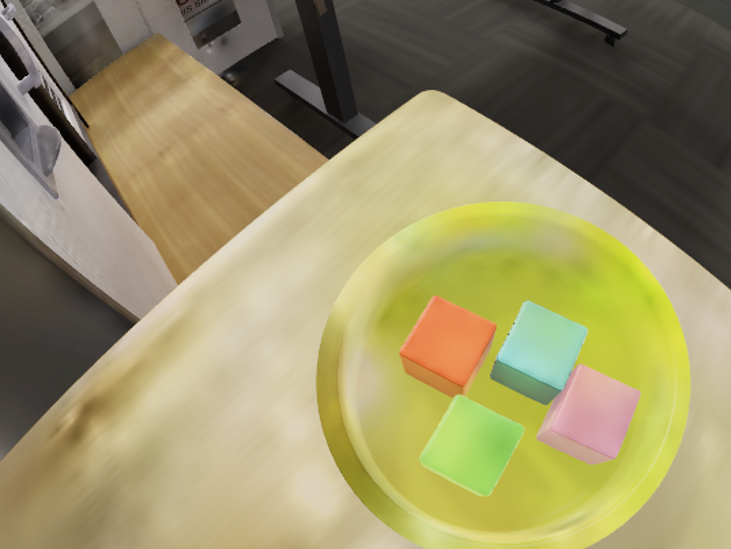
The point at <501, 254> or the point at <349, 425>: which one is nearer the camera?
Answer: The point at <349, 425>
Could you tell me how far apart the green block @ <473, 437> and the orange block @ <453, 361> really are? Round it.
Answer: 3 cm
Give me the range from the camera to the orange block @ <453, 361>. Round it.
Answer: 15 cm
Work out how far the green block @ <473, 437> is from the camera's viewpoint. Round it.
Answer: 13 cm
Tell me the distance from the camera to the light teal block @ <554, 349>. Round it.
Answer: 14 cm
